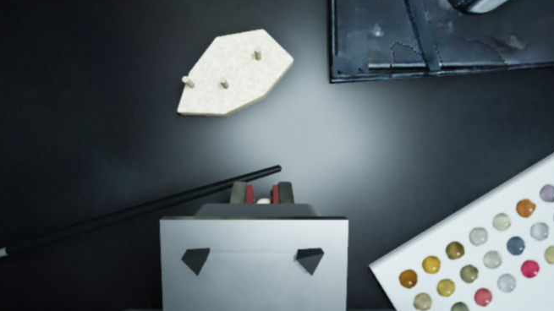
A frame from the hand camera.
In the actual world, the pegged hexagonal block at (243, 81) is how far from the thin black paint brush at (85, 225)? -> 10.9 cm
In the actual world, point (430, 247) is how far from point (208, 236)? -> 16.6 cm
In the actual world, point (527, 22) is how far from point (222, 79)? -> 15.3 cm
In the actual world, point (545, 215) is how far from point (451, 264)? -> 5.4 cm
